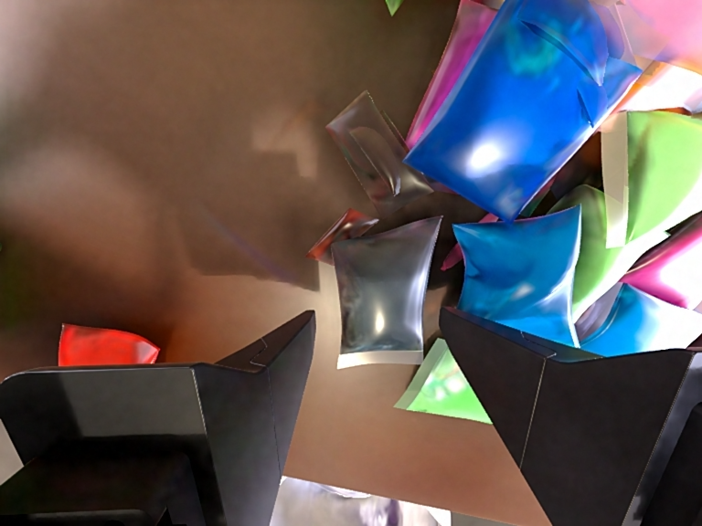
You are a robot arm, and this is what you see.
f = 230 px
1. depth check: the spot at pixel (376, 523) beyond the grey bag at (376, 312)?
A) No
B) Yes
B
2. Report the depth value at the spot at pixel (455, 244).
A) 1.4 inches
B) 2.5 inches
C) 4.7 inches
C
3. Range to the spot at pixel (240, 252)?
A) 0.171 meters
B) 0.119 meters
B
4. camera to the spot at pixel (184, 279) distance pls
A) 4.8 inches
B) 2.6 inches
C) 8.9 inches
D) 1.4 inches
A
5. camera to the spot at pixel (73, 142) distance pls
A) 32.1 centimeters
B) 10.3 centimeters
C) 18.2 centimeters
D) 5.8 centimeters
B
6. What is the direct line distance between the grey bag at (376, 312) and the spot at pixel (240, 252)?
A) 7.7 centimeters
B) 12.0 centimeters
A
